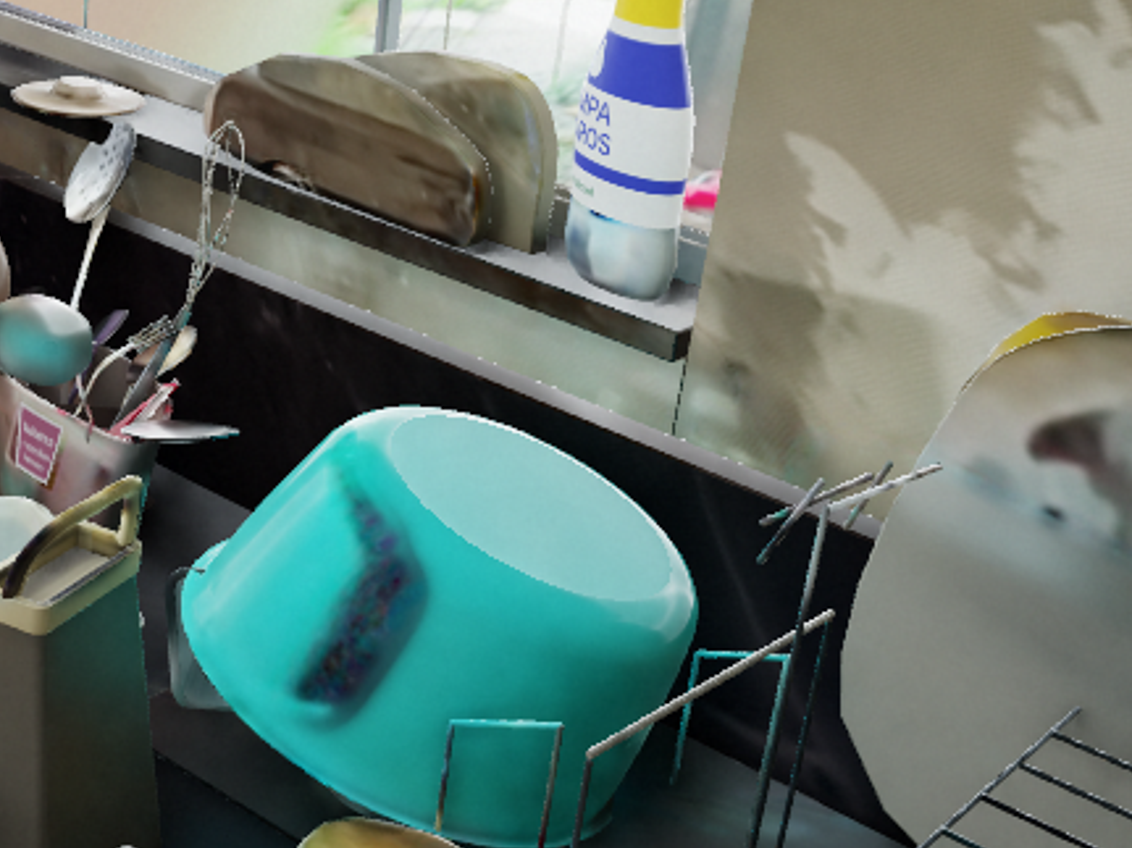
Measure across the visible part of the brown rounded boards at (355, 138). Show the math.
Physical span ≈ 9.2 cm
Endpoints: (332, 201), (381, 73)
Apparent span = sqrt((381 - 332)^2 + (201 - 73)^2) = 137 px
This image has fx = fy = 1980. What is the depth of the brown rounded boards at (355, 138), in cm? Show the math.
Distance from the camera = focal length * physical span / apparent span = 1980 * 9.2 / 137 = 133.0 cm
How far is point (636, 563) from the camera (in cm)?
108.5
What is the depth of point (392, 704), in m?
1.021
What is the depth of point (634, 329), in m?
1.173
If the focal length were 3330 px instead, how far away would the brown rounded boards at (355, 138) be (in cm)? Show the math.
Distance from the camera = focal length * physical span / apparent span = 3330 * 9.2 / 137 = 223.6 cm
